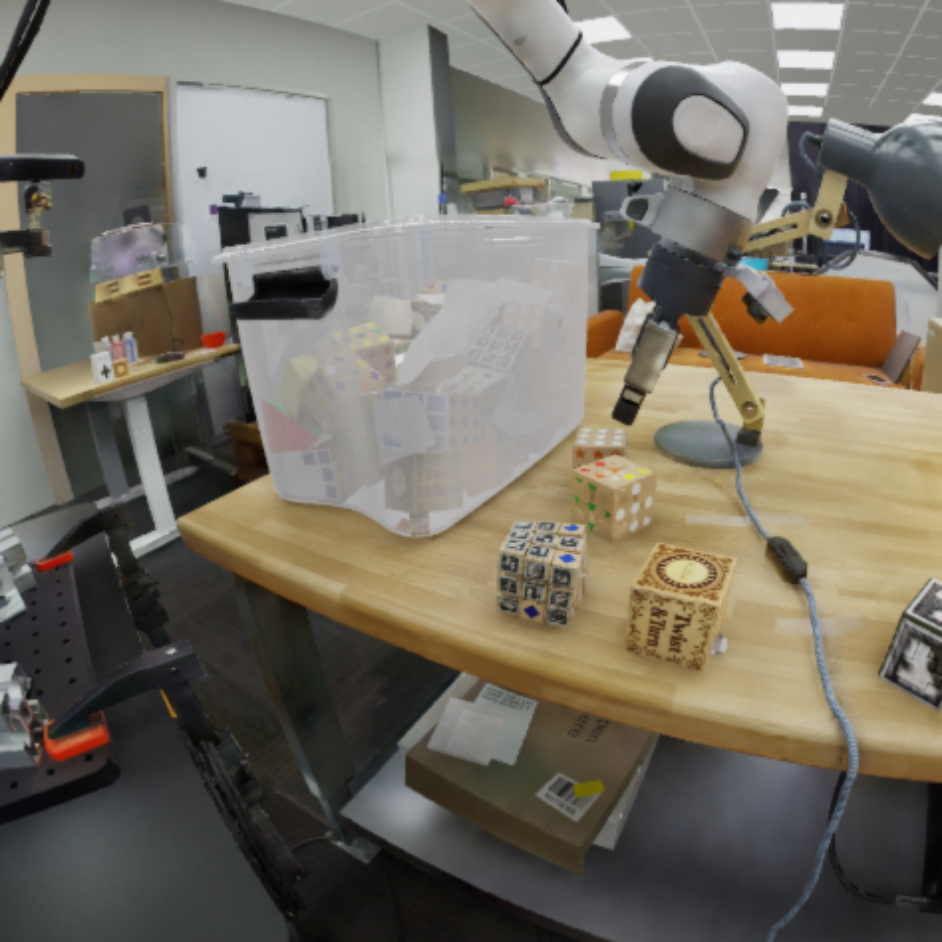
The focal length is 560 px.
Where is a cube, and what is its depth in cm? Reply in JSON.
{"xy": [543, 577], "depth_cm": 37.6}
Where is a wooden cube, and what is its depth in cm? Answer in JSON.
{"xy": [611, 511], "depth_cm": 48.0}
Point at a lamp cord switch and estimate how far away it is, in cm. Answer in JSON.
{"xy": [787, 563], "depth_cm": 39.5}
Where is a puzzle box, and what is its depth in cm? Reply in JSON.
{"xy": [668, 611], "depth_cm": 32.3}
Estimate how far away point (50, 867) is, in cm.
15.5
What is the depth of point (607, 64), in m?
0.403
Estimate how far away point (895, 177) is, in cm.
39.9
